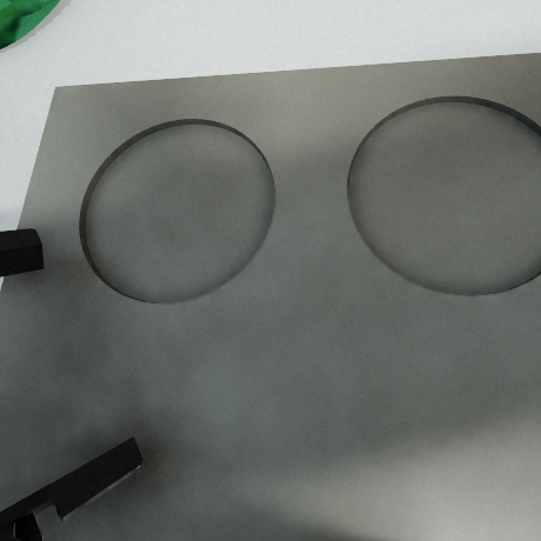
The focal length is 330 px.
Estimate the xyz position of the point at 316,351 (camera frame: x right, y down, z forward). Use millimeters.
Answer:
(16, 27, 110)

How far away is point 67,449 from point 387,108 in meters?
0.167

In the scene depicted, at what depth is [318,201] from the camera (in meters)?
0.124

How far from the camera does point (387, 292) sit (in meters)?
0.110

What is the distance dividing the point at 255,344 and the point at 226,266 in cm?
3.2

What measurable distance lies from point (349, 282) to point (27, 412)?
0.118 metres

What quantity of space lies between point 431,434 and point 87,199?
154 mm

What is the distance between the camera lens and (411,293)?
0.108 m

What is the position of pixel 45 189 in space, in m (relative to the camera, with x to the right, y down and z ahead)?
(-0.092, -0.034, 0.151)

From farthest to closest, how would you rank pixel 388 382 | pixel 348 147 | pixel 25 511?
pixel 348 147
pixel 388 382
pixel 25 511

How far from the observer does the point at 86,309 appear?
0.132m

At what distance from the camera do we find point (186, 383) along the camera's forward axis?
0.116m

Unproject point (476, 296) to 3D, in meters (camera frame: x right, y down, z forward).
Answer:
(0.069, 0.009, 0.103)

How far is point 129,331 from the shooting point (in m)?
0.126

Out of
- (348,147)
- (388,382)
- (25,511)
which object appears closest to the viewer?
(25,511)

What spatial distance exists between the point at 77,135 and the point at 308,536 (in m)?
0.175

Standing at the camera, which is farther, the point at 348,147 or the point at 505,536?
the point at 348,147

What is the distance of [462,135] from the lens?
0.122 meters

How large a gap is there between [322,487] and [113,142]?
153 millimetres

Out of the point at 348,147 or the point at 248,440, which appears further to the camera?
the point at 348,147

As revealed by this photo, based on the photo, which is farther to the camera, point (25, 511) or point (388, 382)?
point (388, 382)

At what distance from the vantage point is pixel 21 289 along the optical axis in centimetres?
14.0

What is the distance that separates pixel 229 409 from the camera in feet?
0.364
